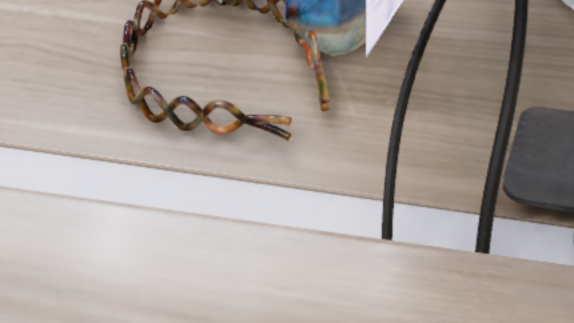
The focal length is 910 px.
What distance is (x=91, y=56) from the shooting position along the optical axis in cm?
60.6

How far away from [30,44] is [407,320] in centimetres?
34.6

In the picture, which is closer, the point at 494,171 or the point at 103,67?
the point at 494,171

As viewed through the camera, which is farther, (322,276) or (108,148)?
(108,148)

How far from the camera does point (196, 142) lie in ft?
1.816

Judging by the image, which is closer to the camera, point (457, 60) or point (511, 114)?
point (511, 114)

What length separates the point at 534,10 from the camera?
25.35 inches

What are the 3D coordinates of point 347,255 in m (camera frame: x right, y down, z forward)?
(0.028, 0.043, 0.422)

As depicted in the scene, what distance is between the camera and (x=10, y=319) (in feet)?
1.302

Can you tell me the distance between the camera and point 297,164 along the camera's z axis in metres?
0.541

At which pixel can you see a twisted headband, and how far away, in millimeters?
(200, 115), 545 millimeters

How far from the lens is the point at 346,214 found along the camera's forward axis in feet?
1.702

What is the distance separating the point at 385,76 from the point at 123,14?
19.0cm

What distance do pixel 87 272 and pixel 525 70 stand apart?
0.328 meters

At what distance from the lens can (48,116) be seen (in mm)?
567

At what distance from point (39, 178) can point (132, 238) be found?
0.133 metres

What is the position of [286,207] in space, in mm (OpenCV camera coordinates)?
(0, 26, 522)

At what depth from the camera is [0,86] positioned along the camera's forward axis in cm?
58.6
